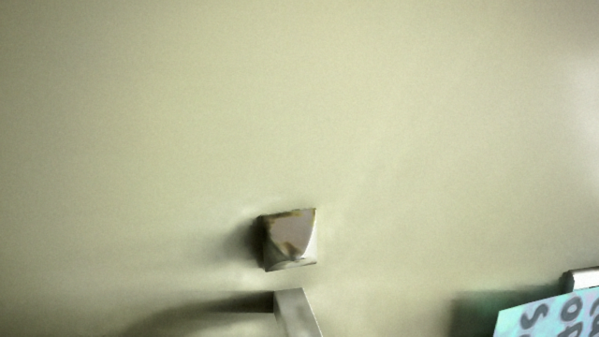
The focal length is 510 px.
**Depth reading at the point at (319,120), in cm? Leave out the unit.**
12.2

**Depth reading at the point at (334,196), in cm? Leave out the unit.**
13.1

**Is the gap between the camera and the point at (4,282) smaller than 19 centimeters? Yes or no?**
yes

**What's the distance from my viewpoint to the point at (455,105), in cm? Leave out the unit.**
13.0

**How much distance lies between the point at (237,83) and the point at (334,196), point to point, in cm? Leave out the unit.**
3.9

